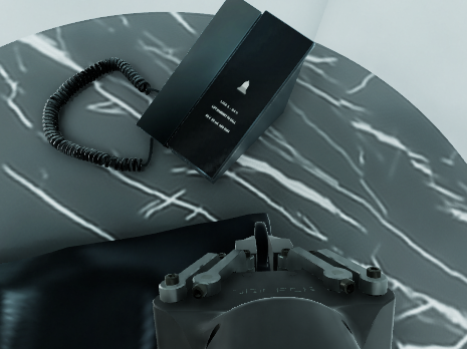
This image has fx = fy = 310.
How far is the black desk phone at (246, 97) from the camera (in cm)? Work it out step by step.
Real size ~ 19.5 cm
Edges: (194, 169), (297, 30)
Size in the image = sqrt((297 - 194)**2 + (169 - 30)**2) = 173 px
Distance = focal length * real size / size in the image = 310 * 19.5 / 173 = 34.9 cm
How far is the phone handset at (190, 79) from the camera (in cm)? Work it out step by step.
Real size ~ 18.9 cm
Edges: (151, 136), (246, 2)
Size in the image = sqrt((246 - 151)**2 + (136 - 2)**2) = 164 px
Distance = focal length * real size / size in the image = 310 * 18.9 / 164 = 35.7 cm
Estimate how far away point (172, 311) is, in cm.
11.2
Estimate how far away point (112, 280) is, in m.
0.238
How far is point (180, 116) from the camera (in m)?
0.367
